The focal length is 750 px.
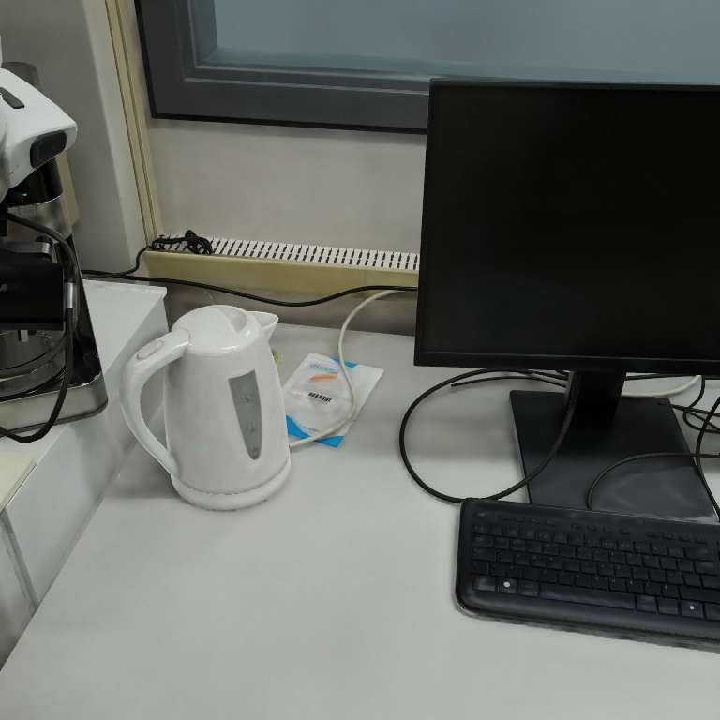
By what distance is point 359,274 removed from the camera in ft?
3.953

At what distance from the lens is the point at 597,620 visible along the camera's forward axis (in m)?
0.813

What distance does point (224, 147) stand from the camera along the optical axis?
1.185 meters

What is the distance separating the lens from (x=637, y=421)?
1091 mm

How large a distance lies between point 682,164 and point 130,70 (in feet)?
2.592

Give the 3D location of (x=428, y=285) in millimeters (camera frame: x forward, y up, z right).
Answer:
(849, 85, 78)

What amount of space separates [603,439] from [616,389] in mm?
75

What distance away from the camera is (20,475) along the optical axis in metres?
0.799

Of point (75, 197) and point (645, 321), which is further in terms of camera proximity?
point (75, 197)

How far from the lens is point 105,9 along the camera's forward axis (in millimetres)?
1040

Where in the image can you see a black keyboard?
(669, 585)

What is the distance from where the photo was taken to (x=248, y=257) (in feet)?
4.013

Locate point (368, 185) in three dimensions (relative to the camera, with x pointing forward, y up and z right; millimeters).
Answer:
(1186, 277, 14)

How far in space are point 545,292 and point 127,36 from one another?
2.360 ft

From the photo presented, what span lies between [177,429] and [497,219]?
1.467 feet

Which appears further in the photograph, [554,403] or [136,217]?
[136,217]

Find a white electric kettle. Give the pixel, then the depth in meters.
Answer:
(235,354), 0.853 meters

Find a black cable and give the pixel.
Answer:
(423, 487)

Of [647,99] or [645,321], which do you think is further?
[645,321]

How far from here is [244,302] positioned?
134.6 cm
